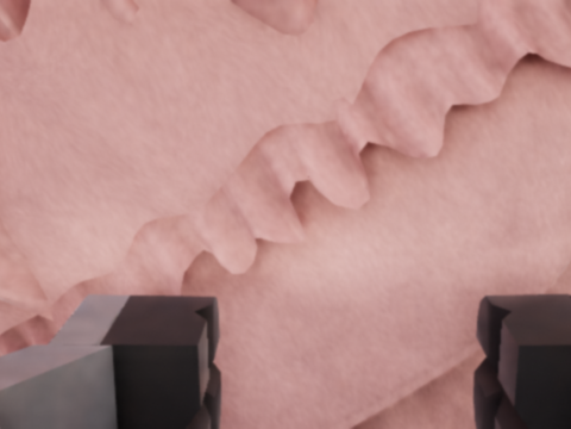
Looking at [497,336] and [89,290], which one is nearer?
[497,336]

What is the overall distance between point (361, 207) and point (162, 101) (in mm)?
32

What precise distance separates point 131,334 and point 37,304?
5.1cm

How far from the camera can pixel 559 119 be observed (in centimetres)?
10.8

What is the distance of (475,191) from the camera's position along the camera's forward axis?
109 millimetres

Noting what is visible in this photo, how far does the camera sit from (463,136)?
109 mm

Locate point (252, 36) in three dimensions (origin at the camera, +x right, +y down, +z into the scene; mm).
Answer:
(-4, -24, 107)

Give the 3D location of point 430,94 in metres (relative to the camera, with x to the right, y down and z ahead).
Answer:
(0.020, -0.016, 0.106)

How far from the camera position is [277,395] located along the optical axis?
0.119m

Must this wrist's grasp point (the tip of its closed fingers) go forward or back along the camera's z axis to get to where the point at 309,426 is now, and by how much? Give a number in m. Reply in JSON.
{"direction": "forward", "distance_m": 0.024}

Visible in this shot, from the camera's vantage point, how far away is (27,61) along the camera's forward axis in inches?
4.25

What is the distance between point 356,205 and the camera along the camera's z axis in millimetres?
108

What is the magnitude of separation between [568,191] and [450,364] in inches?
1.19

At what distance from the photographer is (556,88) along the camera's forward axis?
107mm

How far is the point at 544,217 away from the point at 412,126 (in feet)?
0.081

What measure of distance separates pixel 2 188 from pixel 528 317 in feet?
0.253

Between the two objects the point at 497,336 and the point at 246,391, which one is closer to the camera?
the point at 497,336

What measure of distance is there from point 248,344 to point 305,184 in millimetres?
27

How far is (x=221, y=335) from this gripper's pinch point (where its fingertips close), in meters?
0.031

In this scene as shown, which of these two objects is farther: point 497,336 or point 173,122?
point 173,122

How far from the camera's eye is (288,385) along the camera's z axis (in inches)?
4.68

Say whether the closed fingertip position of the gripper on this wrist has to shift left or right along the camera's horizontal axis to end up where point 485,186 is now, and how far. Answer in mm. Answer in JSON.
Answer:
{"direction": "right", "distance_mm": 21}

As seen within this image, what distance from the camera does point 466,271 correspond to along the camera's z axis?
111 mm

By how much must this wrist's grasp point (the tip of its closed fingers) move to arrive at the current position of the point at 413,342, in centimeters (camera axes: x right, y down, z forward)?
(1.1, 0.2, 2.0)

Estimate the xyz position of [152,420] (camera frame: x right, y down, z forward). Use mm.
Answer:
(-13, 20, 76)
